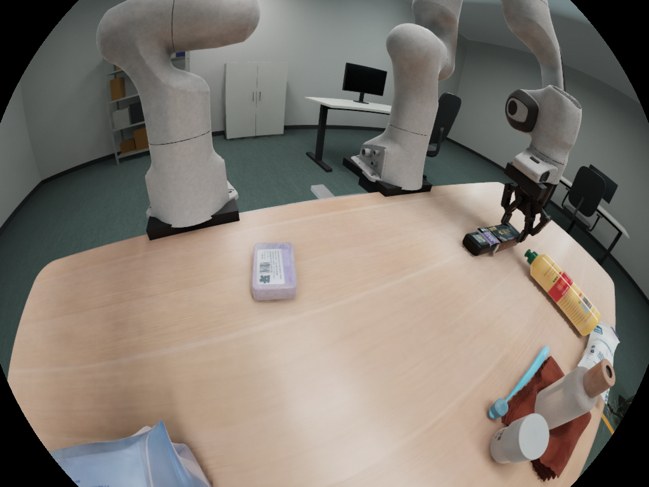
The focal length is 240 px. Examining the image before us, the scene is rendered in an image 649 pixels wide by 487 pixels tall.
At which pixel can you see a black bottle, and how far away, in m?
(478, 245), 0.389 m

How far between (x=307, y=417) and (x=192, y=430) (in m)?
0.113

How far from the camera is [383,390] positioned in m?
0.211

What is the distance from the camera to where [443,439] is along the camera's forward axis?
16.4cm

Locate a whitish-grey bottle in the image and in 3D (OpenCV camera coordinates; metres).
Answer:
(543,401), at (0.273, 0.197, 0.158)

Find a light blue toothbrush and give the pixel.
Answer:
(499, 411)

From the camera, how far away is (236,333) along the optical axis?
244 millimetres

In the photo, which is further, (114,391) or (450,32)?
(450,32)

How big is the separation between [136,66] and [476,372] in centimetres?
59.1

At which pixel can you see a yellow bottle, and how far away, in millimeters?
(552, 282), 314 millimeters

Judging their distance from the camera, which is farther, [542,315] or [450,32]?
[450,32]

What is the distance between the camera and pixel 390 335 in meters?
0.265

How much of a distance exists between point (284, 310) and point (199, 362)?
11.8 centimetres

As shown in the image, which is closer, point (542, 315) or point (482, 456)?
point (482, 456)

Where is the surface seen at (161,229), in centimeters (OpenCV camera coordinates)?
(-27.6, -2.3, 33.8)

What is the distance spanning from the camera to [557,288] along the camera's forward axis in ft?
0.993

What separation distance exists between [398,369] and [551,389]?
0.218 meters

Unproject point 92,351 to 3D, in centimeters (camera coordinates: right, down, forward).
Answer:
(-28.8, 13.4, 17.3)

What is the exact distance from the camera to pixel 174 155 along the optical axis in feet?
0.937

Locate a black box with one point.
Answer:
(511,233)

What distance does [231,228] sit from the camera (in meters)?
0.386

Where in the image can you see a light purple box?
(274,270)

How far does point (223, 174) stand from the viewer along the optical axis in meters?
0.379
